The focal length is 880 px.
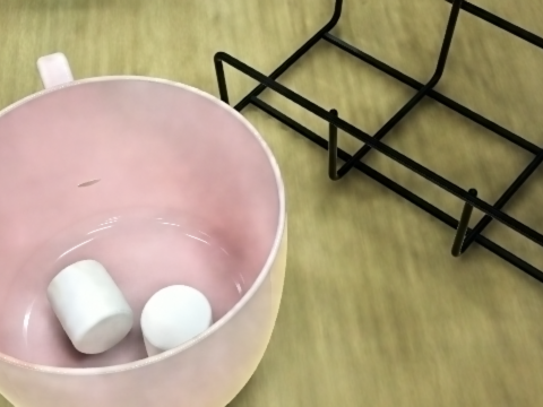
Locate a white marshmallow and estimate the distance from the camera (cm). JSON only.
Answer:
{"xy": [86, 308], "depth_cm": 34.2}

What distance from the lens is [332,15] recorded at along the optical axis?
0.49m

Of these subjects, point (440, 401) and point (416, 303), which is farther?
point (416, 303)

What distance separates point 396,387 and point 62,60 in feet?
0.61

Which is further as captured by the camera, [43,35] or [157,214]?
[43,35]

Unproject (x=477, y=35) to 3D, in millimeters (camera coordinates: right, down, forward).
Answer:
(110, -90, 477)

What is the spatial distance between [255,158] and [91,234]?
10.0cm

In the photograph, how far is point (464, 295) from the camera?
0.38m

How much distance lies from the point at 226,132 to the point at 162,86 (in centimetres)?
3.0

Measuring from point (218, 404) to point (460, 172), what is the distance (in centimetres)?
17.2

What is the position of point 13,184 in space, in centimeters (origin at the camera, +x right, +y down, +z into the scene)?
(-10.4, -0.8, 35.3)

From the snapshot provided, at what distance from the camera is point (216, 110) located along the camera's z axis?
0.33 m

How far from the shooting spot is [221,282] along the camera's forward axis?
0.38m

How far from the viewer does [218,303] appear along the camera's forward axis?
14.63 inches

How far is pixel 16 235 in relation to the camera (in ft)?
1.20

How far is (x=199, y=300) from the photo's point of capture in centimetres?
34.0

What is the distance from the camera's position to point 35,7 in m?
0.50

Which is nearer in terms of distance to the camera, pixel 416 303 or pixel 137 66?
pixel 416 303
